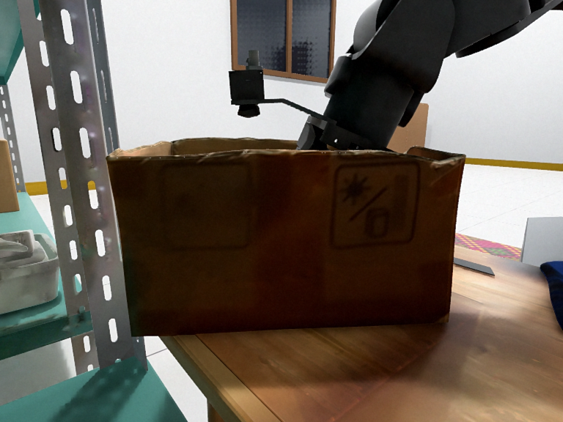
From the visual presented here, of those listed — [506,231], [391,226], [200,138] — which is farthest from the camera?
[506,231]

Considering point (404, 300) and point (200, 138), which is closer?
point (404, 300)

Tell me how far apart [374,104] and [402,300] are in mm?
139

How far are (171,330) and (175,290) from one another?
0.03 meters

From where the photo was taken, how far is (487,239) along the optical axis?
1.43 meters

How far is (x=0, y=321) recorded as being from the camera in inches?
18.03

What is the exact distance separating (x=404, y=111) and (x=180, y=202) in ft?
0.58

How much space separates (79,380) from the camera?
1.128 ft

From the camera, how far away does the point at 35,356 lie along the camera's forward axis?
0.67 m

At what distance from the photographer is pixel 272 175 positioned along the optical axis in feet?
0.67

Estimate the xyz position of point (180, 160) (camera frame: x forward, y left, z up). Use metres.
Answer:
(0.199, 0.060, 0.030)

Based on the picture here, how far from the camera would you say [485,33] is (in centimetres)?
22.5

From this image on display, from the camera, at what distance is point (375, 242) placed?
223 millimetres

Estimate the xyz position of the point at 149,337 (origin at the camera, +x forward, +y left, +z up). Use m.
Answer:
(0.735, 0.290, -0.278)

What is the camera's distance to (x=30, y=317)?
46.8 centimetres

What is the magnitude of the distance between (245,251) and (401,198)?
10.6 cm

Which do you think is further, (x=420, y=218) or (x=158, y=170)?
(x=420, y=218)
